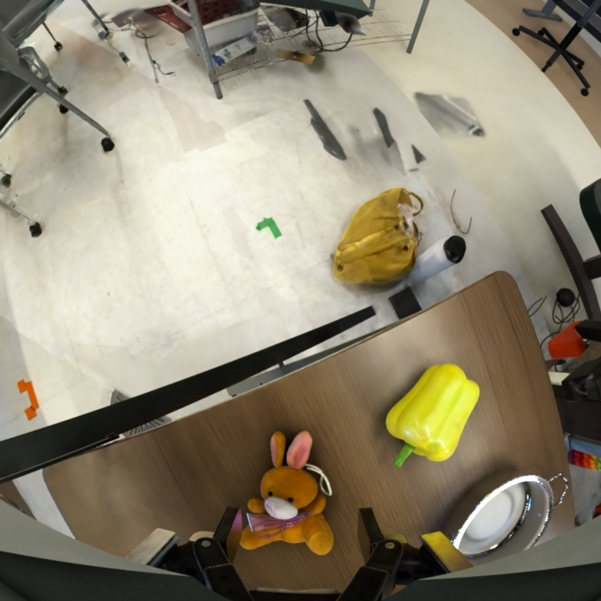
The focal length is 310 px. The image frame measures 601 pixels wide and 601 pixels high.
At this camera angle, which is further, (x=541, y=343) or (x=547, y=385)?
(x=541, y=343)

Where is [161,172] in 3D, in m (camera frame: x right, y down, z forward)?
(-0.498, -0.454, 0.984)

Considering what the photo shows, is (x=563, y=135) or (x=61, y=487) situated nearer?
(x=61, y=487)

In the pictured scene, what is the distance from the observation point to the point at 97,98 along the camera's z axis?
1.055 meters

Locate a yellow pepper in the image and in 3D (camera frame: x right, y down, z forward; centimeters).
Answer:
(434, 406), at (7.6, 6.1, 16.1)

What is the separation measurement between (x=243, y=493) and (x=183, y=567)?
9.7 cm

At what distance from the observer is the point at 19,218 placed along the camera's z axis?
38.18 inches

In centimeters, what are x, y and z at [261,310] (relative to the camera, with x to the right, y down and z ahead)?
(-11.3, 2.9, 91.5)

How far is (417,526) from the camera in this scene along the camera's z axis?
0.187 m

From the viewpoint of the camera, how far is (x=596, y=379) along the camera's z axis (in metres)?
0.174

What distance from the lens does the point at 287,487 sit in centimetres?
16.7

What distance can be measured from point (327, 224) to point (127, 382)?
812 millimetres

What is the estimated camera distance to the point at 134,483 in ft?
0.623

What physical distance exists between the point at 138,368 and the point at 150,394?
694mm

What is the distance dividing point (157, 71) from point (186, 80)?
202 mm

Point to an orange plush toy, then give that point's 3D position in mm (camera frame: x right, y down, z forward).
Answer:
[301,523], at (0, 140, 163)

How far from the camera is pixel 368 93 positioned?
1.037m

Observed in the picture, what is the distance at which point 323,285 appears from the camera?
92.6cm

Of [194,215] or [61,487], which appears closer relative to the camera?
[61,487]
